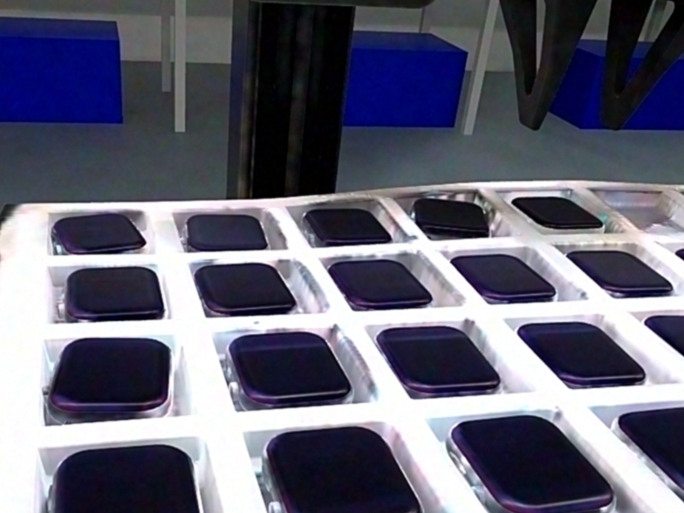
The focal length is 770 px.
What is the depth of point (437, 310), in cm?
30.2
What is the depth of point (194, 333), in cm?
27.2
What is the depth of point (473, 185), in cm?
41.4
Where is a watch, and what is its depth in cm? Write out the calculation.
Pixel: (335, 498)
Edges: (273, 496), (408, 479)
Apparent span = sqrt((408 - 273)**2 + (496 - 479)**2) = 136 px
Actual span ~ 3.7 cm
Depth = focal length * actual span / apparent span = 770 * 3.7 / 136 = 20.9 cm
